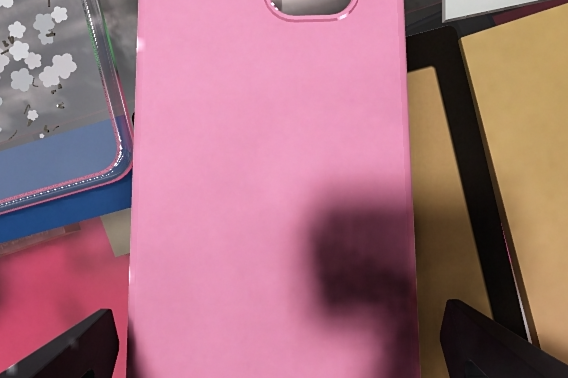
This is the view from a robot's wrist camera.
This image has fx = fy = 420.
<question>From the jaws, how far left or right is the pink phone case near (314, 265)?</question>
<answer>From here, 10 mm to the right.</answer>
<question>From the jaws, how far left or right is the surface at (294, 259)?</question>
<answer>From here, 4 mm to the right.</answer>
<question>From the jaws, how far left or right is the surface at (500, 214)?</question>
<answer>From here, 70 mm to the right.</answer>
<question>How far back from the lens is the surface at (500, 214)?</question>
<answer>About 130 mm.</answer>
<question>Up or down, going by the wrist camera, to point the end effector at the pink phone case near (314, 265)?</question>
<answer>Should be up.</answer>
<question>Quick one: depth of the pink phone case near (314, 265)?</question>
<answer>Depth: 115 mm.</answer>
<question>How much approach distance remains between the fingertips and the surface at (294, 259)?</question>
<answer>I'd say 10 mm.</answer>
